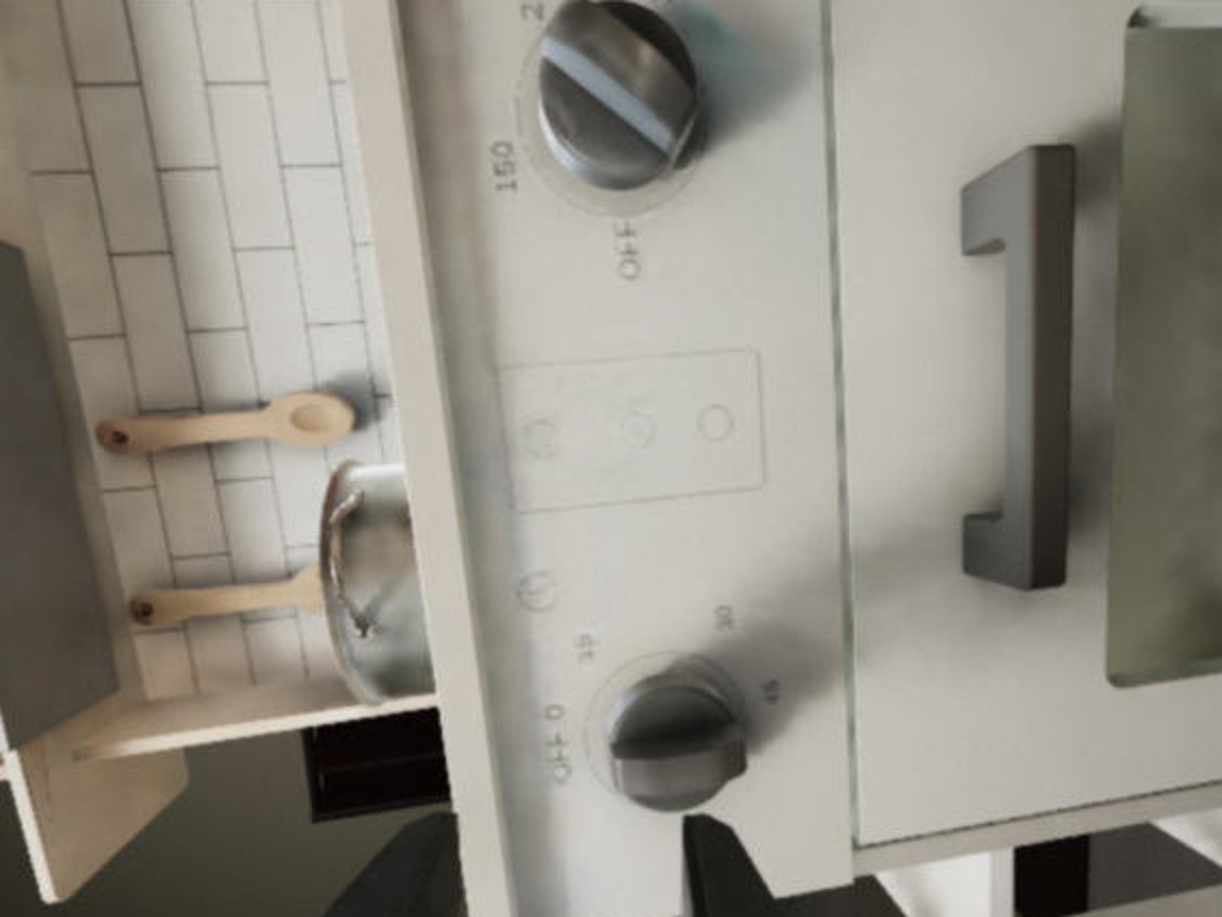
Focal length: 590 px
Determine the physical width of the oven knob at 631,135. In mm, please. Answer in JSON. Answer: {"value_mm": 40}
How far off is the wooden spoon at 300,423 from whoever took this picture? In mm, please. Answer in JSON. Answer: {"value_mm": 386}
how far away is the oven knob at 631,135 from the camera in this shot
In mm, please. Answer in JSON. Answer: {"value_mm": 150}
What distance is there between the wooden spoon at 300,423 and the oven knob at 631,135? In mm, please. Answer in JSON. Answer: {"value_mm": 319}
